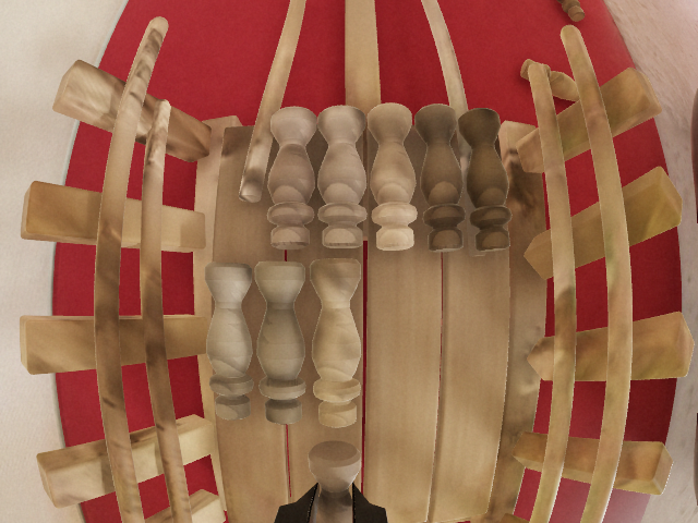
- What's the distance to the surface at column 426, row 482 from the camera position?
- 149 millimetres
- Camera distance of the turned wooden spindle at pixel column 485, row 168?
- 143 millimetres
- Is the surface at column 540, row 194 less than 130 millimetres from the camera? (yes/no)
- No
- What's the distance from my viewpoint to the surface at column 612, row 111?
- 101 millimetres
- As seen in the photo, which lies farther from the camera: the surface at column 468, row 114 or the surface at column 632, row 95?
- The surface at column 468, row 114
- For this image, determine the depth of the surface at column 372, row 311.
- 157 millimetres
